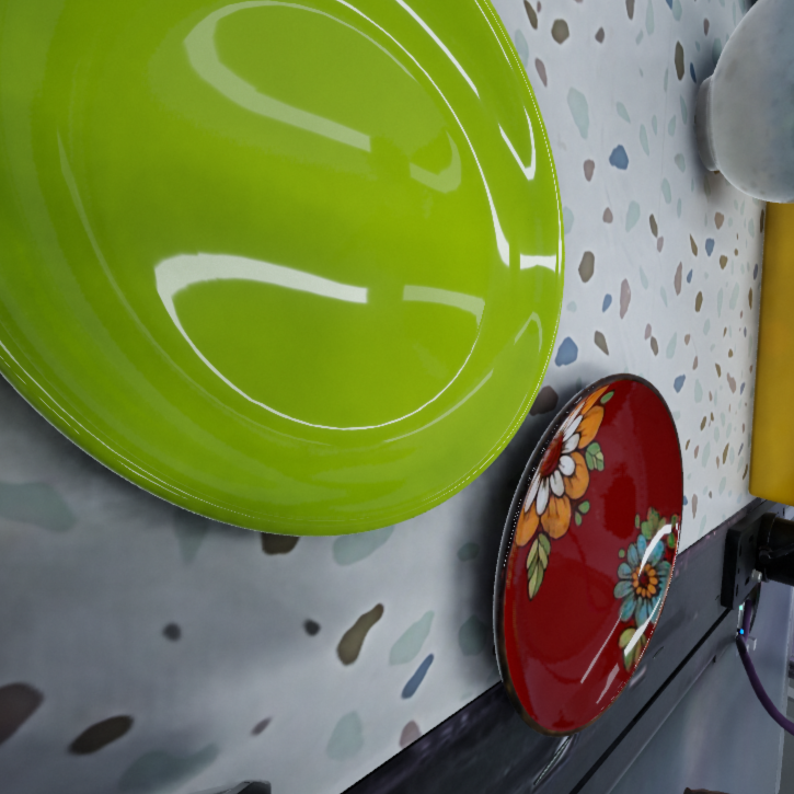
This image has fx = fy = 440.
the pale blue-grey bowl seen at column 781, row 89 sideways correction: right: 0.154 metres
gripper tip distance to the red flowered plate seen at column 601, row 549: 0.141 metres
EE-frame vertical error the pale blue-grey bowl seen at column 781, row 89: up: 0.219 metres
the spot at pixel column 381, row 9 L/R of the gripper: left
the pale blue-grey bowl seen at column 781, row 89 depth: 0.213 metres
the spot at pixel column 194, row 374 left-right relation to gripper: left
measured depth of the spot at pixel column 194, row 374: 0.090 metres
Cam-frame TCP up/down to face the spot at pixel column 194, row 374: up
